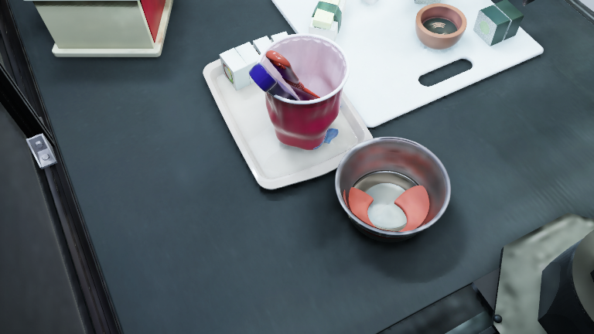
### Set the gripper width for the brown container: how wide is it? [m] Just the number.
0.064

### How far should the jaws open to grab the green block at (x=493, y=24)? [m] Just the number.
0.046

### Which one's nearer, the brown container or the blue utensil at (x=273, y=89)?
blue utensil

